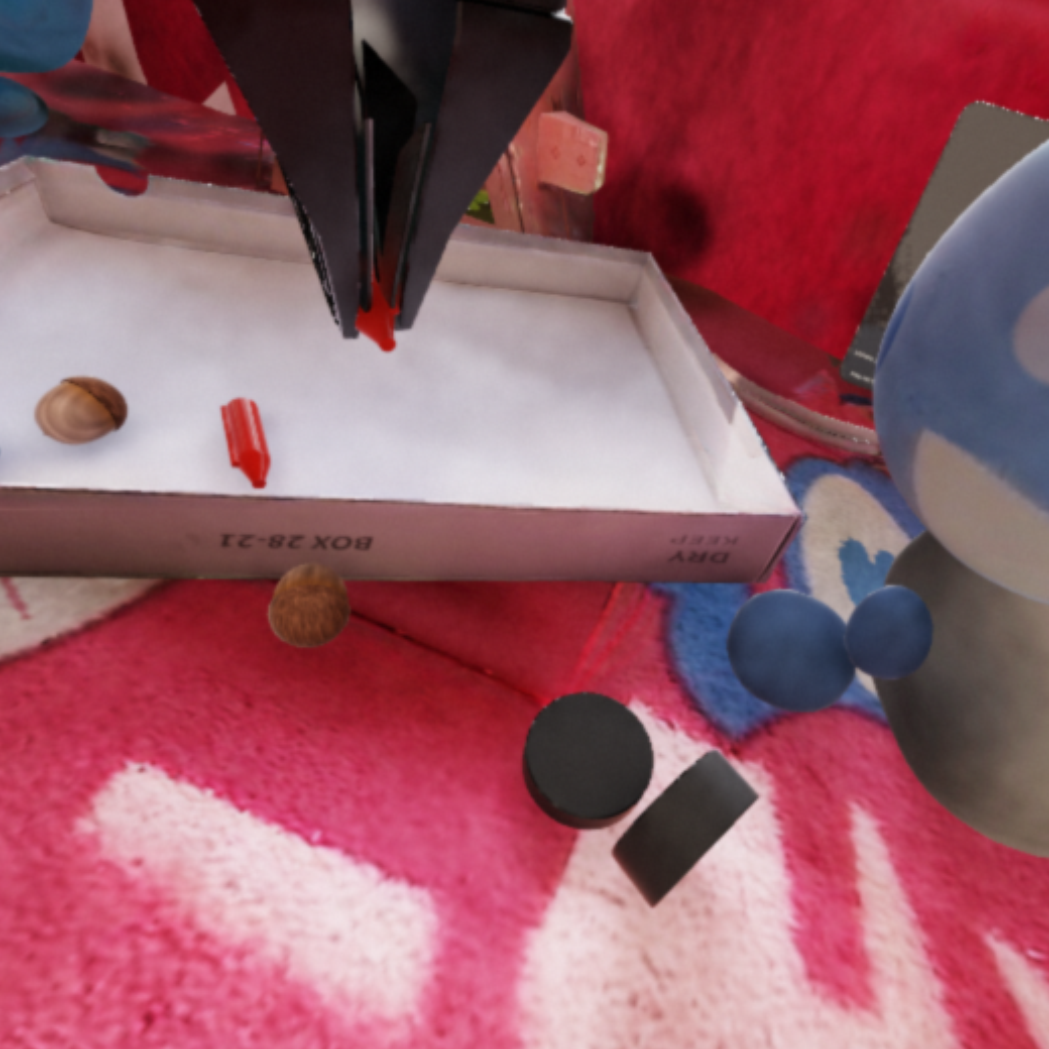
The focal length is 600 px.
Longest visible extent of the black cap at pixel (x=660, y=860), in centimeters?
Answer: 3.0
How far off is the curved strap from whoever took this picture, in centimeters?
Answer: 27.2
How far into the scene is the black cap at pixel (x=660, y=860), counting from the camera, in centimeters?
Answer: 11.3
